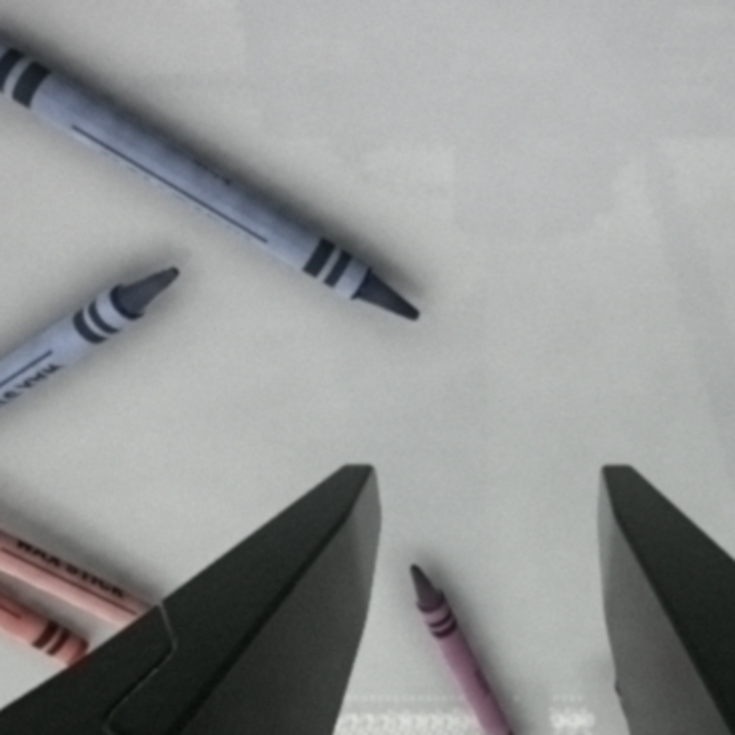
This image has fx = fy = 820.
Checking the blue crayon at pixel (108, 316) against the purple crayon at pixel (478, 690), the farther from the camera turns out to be the purple crayon.
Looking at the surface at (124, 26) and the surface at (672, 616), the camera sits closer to the surface at (672, 616).
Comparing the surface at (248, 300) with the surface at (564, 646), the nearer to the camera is the surface at (248, 300).
